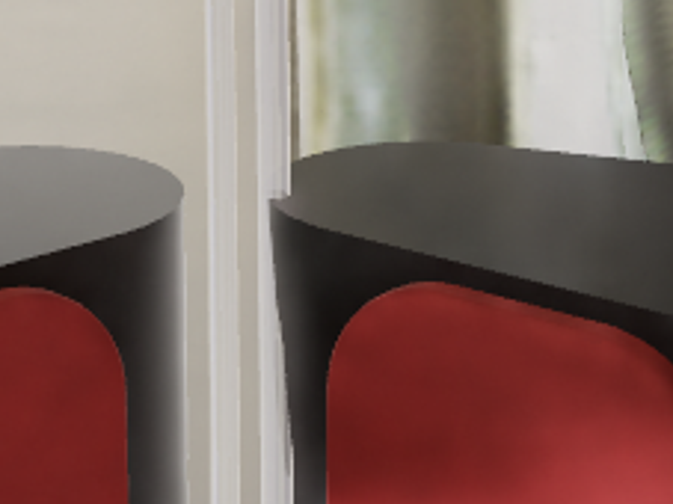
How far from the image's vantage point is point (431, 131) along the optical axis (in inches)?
8.63

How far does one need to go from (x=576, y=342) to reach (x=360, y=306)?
0.063 ft

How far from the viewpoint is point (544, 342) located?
143mm

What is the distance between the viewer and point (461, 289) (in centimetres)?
14.8

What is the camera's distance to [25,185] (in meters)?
0.164

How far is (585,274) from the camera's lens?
0.146 m

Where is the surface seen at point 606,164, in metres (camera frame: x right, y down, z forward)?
(0.020, -0.007, 0.170)

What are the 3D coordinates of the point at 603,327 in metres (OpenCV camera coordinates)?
(0.017, 0.005, 0.142)

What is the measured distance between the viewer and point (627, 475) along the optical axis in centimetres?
14.1

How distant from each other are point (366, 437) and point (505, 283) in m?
0.016

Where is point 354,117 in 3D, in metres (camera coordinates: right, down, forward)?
(0.002, -0.013, 0.221)

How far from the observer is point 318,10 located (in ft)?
0.727

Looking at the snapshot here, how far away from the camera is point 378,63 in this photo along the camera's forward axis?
22.0 centimetres

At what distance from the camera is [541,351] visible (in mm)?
143
